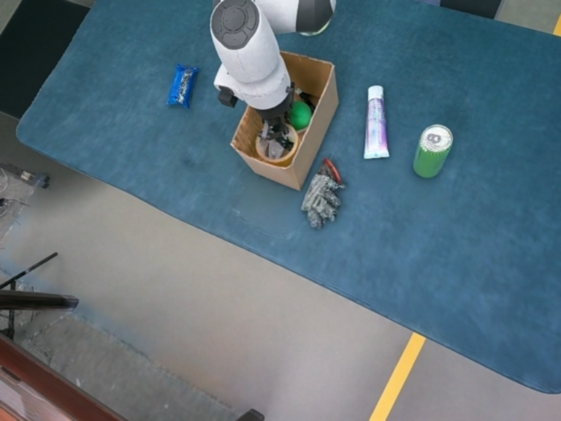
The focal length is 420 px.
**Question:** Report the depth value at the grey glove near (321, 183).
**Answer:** Approx. 35.8 inches.

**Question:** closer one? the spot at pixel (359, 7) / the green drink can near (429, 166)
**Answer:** The green drink can near (429, 166).

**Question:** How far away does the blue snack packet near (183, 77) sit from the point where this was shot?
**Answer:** Approx. 41.1 inches.

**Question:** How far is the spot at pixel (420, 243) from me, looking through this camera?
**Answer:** Approx. 34.1 inches.

